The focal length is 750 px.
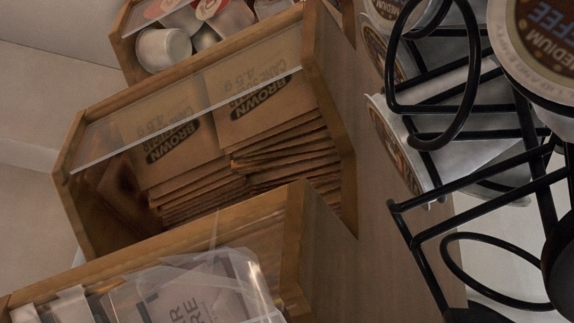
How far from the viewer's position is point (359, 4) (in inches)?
17.80

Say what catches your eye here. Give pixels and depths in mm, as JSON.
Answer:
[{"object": "black coffee pod rack", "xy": [573, 250], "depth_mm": 195}]

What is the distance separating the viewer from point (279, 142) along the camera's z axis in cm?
38.9

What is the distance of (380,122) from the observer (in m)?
0.28

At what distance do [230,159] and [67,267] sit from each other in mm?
157

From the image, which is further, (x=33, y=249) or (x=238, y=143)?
(x=33, y=249)

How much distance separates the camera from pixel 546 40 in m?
0.17

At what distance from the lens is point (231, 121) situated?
0.40 m

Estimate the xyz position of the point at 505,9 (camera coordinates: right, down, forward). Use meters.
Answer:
(0.052, -0.036, 0.176)

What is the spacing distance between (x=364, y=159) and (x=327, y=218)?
7.2cm

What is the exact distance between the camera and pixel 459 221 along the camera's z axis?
22.0cm

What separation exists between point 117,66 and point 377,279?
350 millimetres

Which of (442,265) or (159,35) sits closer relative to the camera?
(442,265)

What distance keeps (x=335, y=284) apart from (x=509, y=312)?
1.847ft

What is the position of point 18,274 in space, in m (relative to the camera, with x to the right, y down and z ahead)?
(-0.169, 0.071, 0.469)

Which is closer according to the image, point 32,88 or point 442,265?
point 442,265

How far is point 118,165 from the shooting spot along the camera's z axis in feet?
1.43

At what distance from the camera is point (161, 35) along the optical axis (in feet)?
1.67
